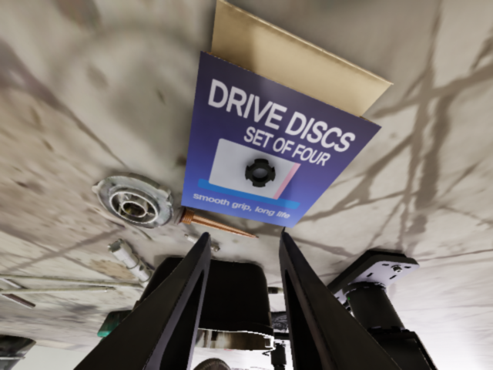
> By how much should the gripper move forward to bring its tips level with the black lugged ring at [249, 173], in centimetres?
4.9 cm
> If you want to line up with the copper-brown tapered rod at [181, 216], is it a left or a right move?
left
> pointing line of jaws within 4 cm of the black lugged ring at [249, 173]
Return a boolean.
true
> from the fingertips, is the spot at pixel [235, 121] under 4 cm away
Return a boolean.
false
